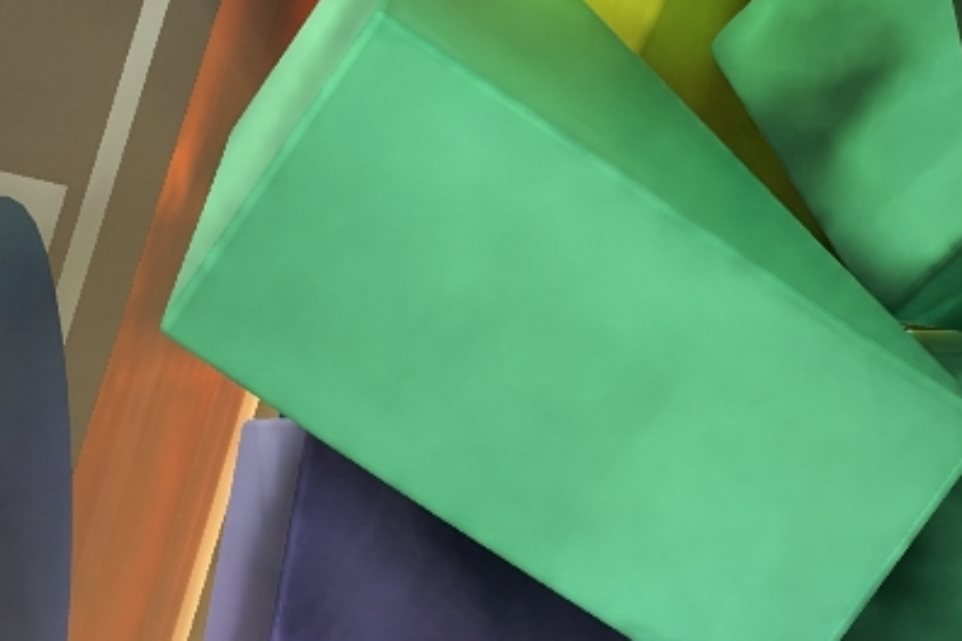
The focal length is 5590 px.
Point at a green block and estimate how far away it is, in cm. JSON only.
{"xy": [674, 438], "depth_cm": 52.6}
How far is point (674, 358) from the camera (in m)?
0.524
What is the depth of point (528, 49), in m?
0.535
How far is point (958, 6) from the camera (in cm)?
48.0
